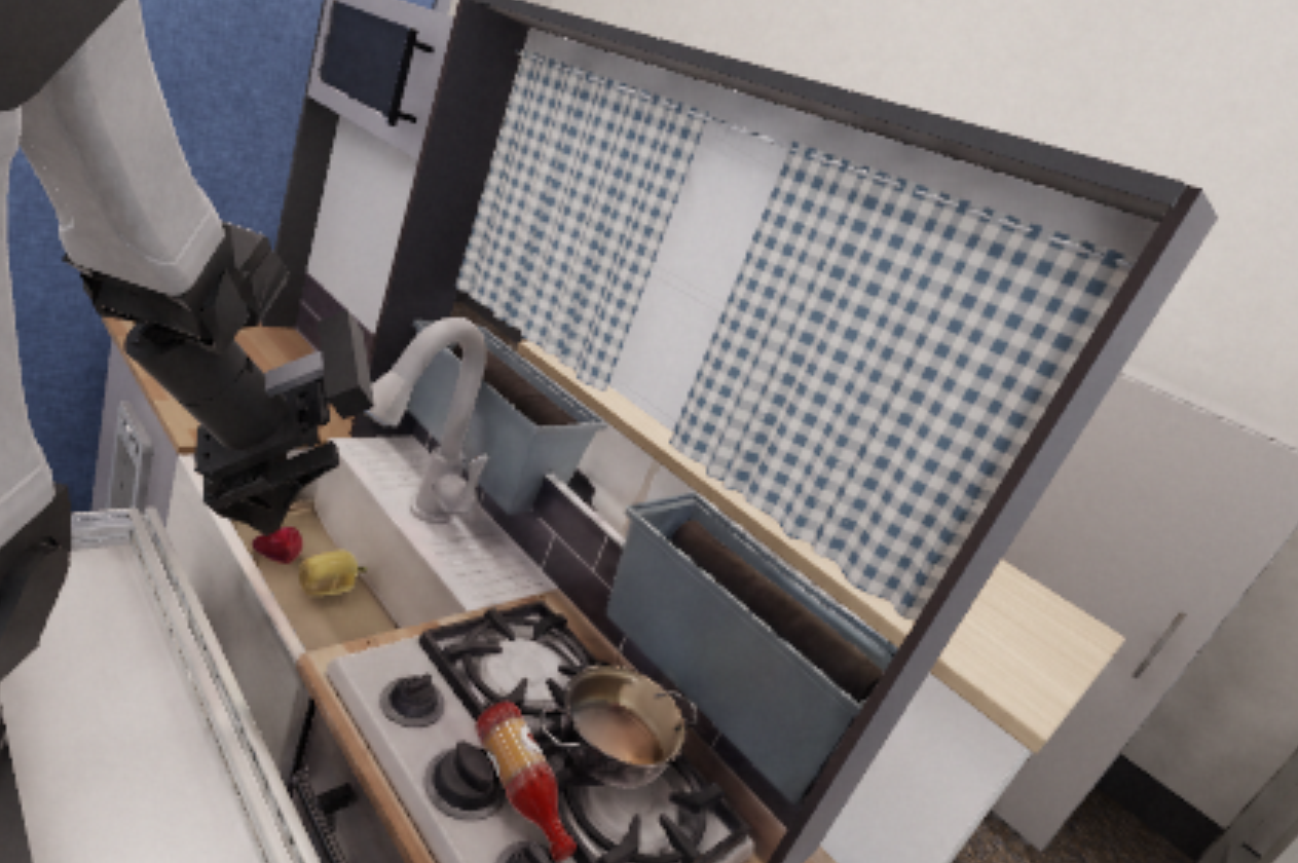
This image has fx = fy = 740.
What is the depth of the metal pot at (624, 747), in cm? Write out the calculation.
Actual span ≈ 9.6 cm
Edge pixels: (573, 678), (668, 764)
Apparent span = √((668 - 573)² + (764 - 678)²) = 128 px
Depth = focal length · actual span / apparent span = 740 · 9.6 / 128 = 55.5 cm
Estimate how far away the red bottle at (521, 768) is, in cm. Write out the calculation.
Actual span ≈ 11.1 cm
Edge pixels: (491, 706), (566, 857)
Apparent span = √((566 - 491)² + (857 - 706)²) = 169 px
Depth = focal length · actual span / apparent span = 740 · 11.1 / 169 = 48.6 cm
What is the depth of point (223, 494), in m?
0.558
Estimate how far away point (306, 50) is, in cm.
106.0
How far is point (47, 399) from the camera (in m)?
1.060
